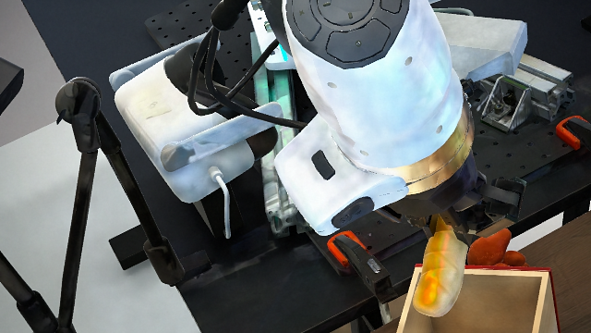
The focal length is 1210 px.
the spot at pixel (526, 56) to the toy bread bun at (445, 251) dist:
0.40 m
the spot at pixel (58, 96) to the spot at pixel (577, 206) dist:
0.57 m
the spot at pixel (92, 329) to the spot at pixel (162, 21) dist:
0.88 m
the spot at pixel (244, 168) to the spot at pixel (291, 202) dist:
0.06 m
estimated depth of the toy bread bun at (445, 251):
0.94 m
